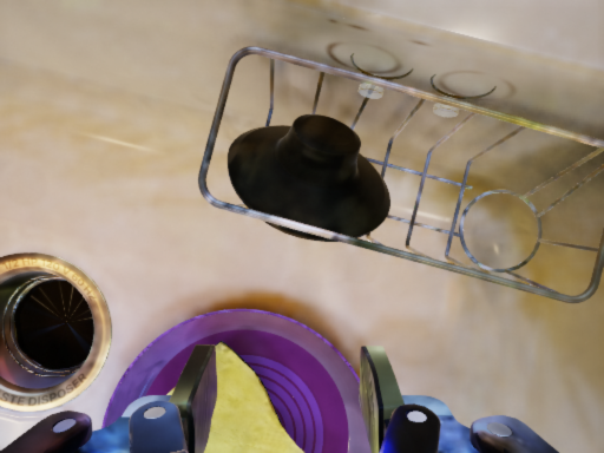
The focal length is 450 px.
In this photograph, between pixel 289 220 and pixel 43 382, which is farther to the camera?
pixel 43 382

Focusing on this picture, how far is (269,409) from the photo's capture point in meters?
0.302

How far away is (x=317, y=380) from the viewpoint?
0.327 meters

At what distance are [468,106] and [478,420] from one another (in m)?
0.130

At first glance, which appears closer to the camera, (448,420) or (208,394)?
(448,420)

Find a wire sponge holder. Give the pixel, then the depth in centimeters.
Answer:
[313,64], 19.0 centimeters

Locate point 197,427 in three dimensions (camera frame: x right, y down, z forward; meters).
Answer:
(-0.029, 0.056, 0.125)

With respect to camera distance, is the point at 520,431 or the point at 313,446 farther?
the point at 313,446

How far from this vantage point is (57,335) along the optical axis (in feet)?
1.246

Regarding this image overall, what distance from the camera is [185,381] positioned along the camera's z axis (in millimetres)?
129

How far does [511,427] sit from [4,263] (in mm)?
349

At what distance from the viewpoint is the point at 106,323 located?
1.091 feet

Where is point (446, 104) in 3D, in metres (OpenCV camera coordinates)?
(0.062, -0.052, 0.192)

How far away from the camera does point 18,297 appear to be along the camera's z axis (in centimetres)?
36.7

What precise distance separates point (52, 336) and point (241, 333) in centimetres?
17.4

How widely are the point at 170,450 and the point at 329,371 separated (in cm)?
24.1

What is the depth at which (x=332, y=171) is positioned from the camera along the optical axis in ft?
0.655

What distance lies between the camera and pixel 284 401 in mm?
326
